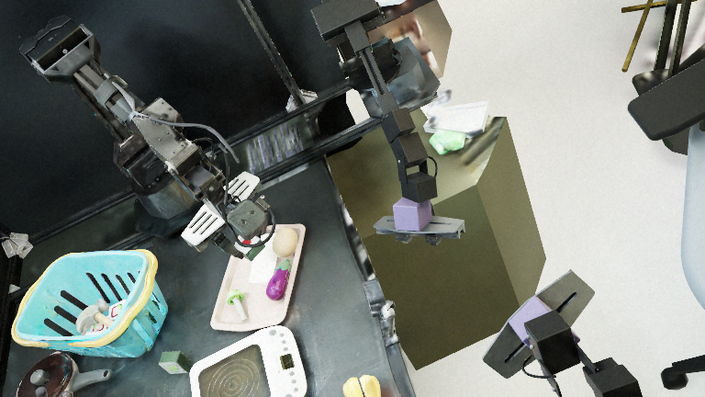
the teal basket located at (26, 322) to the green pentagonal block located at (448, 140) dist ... 94 cm
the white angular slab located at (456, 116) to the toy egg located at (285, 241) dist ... 59 cm
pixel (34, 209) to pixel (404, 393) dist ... 102 cm
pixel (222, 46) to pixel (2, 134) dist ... 49 cm
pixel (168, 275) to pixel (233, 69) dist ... 46 cm
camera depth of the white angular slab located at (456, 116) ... 158 cm
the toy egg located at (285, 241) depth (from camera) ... 120 cm
